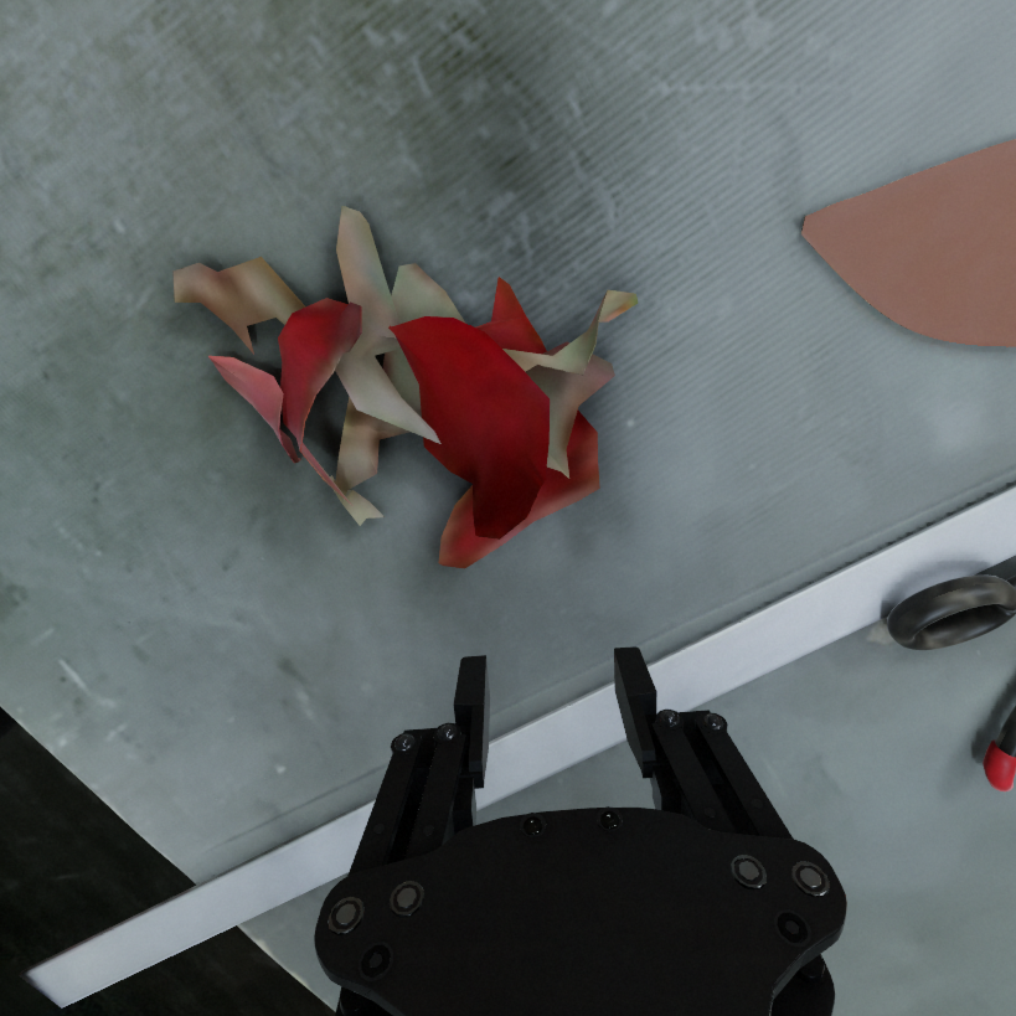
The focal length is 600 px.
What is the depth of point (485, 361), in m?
0.18
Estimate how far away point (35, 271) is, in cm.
18.5
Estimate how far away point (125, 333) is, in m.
0.19
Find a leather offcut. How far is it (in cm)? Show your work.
Location: (495, 407)
Endpoints: (455, 317), (517, 524)
Size in the image = √((517 − 455)² + (524 − 317)²) = 216 px
True size ≈ 6.5 cm
Distance from the camera = focal length × true size ÷ size in the image = 600 × 6.5 ÷ 216 = 18.1 cm
